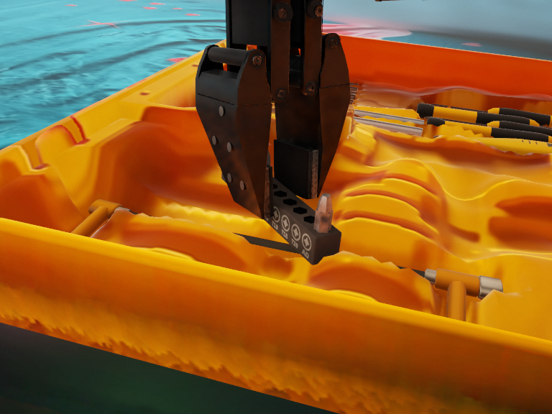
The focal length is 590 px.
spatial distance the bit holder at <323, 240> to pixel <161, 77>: 6.5 inches
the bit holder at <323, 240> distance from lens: 8.4 inches
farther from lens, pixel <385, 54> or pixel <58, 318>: pixel <385, 54>
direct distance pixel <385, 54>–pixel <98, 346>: 14.1 inches
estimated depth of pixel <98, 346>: 7.3 inches
